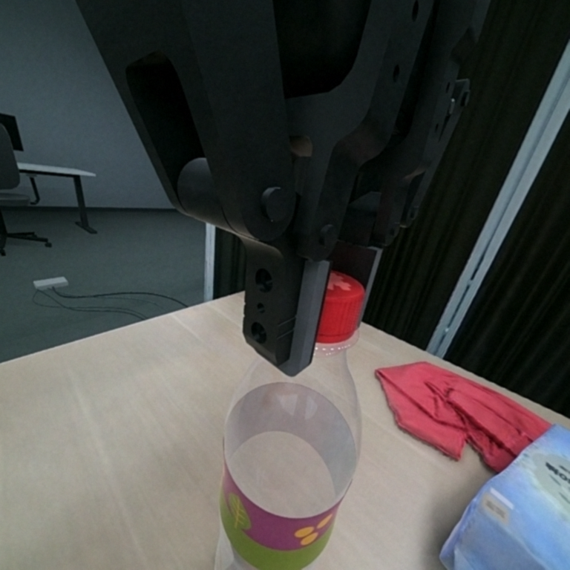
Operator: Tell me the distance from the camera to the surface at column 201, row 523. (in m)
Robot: Around 0.222 metres.
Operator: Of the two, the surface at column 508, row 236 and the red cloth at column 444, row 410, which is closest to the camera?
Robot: The red cloth at column 444, row 410.
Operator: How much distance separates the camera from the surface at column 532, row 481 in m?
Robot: Around 0.222 metres.
